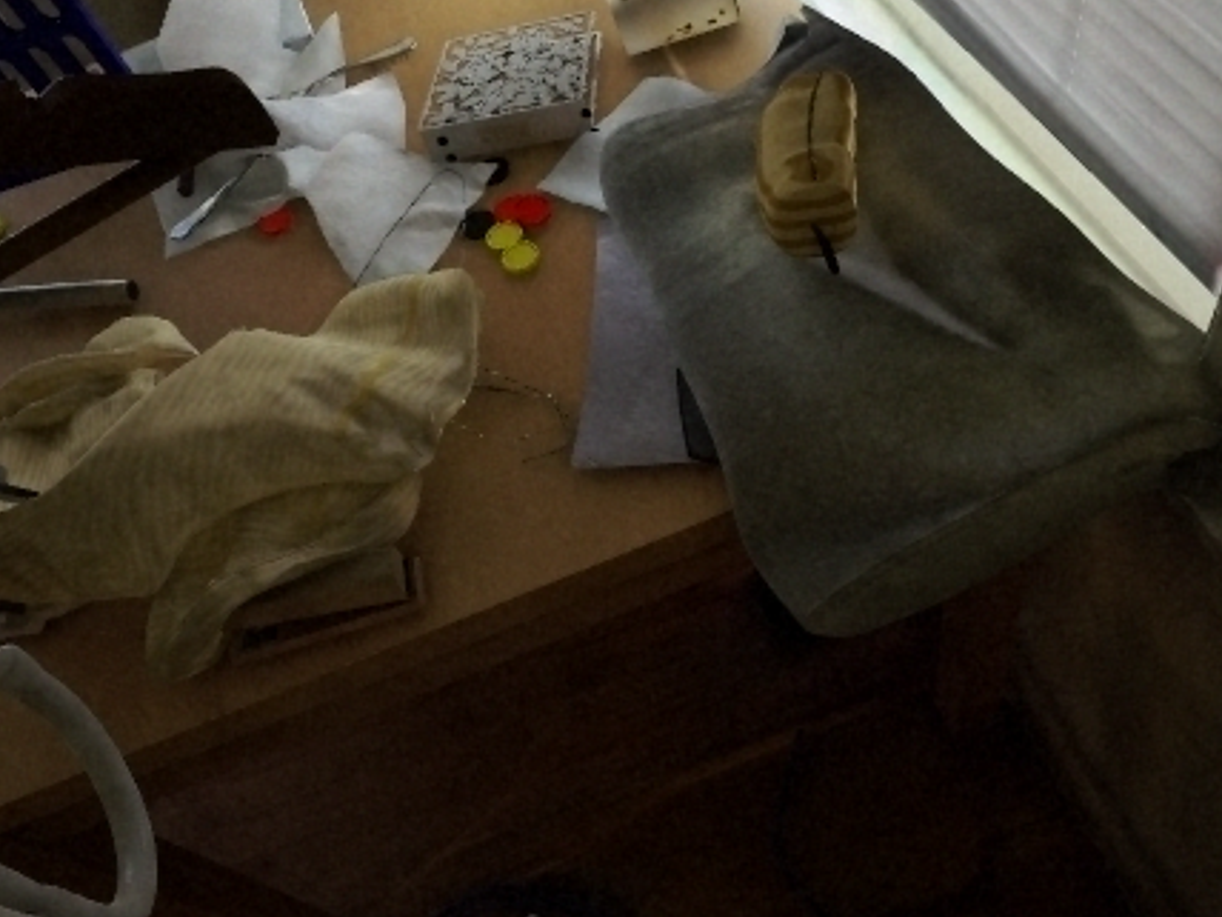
1. Is the brown striped block @ (786, 167) more than 100 mm in width?
No.
2. Along the viewing direction, how far away is the yellow striped cloth @ (209, 475), in millimetres?
687 mm.
3. Estimate how far from the lens the white floral box @ (452, 147) is. Report lengths in millimetres.
951 mm.
4. Is it the wooden hanger @ (178, 107) or the brown striped block @ (786, 167) that's closer to the camera?
The wooden hanger.
5. Say the depth of the grey folded towel @ (969, 295). Report lengths in millimetres.
663 mm.
